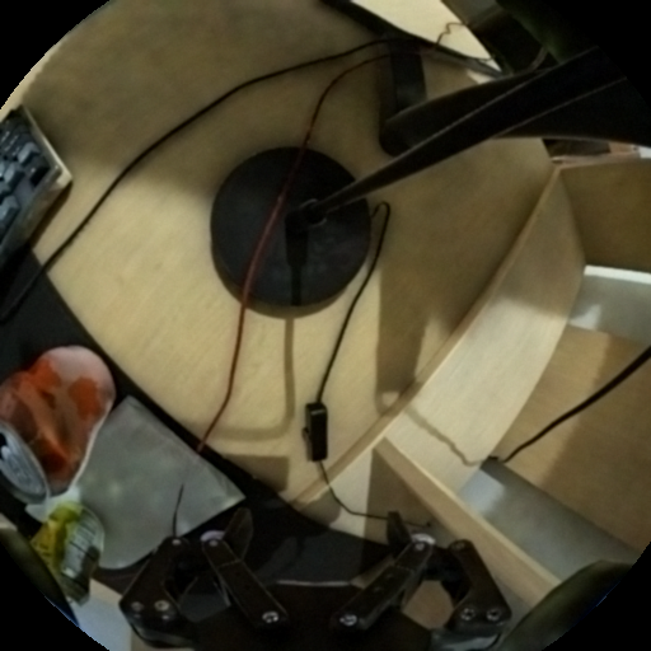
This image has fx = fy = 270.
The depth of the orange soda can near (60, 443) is 8 centimeters.
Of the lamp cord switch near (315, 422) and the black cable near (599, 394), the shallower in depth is the black cable.
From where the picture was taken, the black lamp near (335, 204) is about 11 centimeters away.
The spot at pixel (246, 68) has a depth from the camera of 15 centimeters.
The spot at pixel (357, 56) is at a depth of 18 centimeters.
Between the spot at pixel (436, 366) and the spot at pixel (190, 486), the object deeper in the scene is the spot at pixel (436, 366).
